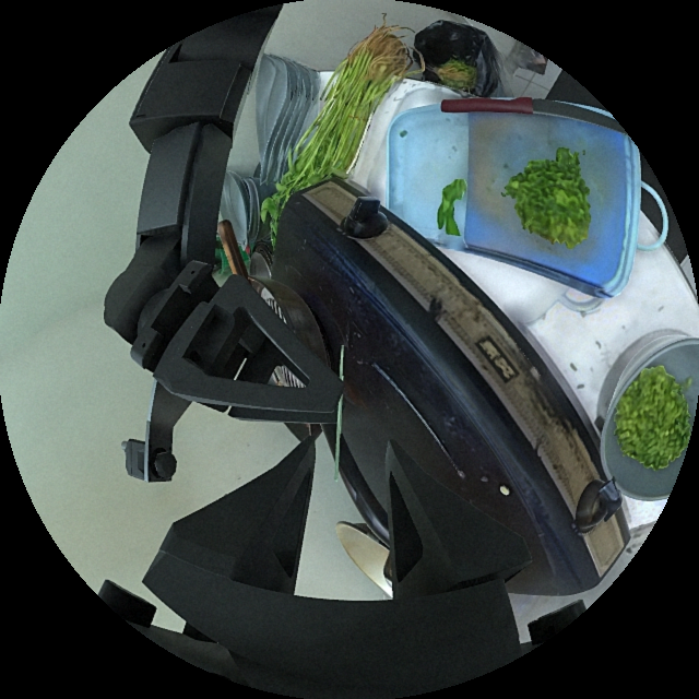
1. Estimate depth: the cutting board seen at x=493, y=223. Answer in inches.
7.4
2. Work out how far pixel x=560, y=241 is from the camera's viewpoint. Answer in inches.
5.5
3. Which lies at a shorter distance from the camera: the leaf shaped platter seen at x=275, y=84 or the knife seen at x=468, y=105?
knife
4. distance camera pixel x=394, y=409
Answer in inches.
10.5
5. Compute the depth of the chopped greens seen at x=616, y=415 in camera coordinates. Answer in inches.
5.0
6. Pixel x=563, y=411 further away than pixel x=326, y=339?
no
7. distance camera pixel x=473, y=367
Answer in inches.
7.5
